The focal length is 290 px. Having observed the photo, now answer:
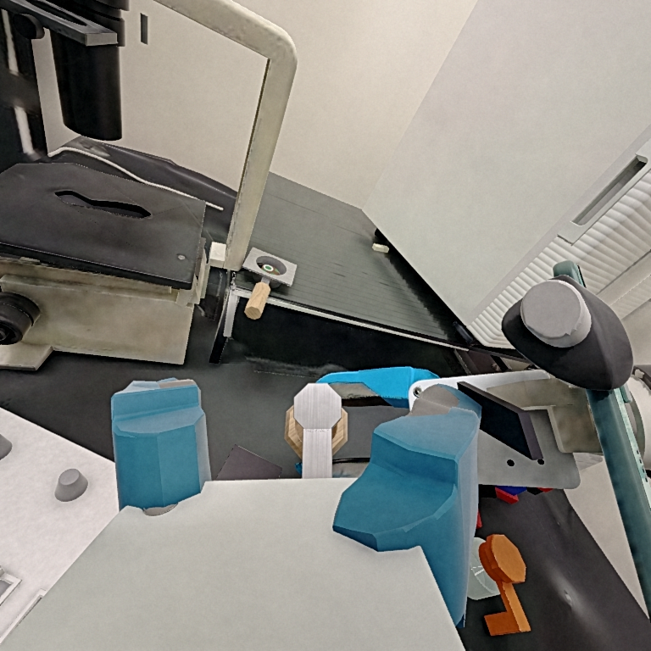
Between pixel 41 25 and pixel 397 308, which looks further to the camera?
pixel 397 308

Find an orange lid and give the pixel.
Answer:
[502, 562]

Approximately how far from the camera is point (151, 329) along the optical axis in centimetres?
37.2

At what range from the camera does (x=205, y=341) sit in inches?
19.07

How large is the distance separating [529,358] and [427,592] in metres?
0.085

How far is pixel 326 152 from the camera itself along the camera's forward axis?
1.047 meters

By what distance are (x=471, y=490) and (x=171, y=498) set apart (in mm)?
78

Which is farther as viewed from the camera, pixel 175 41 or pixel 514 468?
pixel 175 41

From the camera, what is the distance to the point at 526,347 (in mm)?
104

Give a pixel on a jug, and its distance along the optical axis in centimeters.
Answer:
(509,622), 31.8 centimeters

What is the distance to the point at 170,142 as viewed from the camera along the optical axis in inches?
37.01

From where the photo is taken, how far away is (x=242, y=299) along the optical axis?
23.73 inches

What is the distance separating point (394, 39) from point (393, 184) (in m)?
0.628

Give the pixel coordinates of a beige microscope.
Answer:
[78,286]

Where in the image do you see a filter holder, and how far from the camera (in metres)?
[256,312], 0.320 metres

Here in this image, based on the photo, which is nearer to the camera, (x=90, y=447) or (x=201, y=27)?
(x=90, y=447)

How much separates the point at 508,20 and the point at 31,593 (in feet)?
2.724

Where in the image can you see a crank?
[323, 401]

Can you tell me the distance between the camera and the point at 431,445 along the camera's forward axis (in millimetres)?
76

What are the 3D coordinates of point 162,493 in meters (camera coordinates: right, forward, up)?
(-0.038, 0.067, -0.039)

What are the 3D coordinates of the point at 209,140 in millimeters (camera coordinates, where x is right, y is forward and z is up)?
(-377, 956, 604)

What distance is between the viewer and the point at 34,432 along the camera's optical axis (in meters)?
0.294
